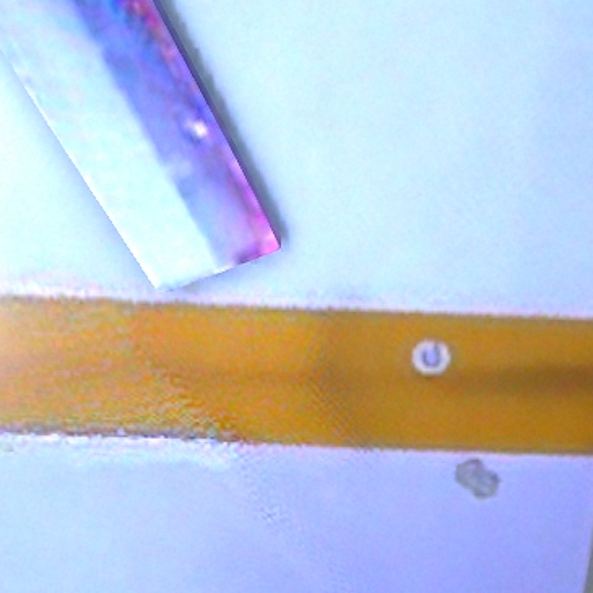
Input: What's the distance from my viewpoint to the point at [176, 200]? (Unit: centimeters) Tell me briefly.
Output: In this image, the depth of the point at [176, 200] is roughly 25.7 centimeters.
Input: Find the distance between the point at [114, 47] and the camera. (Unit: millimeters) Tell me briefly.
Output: The point at [114, 47] has a depth from the camera of 236 millimeters.
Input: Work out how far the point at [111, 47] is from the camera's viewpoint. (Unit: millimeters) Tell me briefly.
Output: From where the picture was taken, the point at [111, 47] is about 236 millimeters away.
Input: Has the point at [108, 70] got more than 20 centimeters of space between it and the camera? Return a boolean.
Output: True
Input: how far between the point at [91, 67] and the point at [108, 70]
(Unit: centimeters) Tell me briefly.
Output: The Euclidean distance from the point at [91, 67] to the point at [108, 70] measures 0.4 centimeters.
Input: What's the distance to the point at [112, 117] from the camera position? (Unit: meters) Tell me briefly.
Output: Along the camera's viewing axis, the point at [112, 117] is 0.246 meters out.
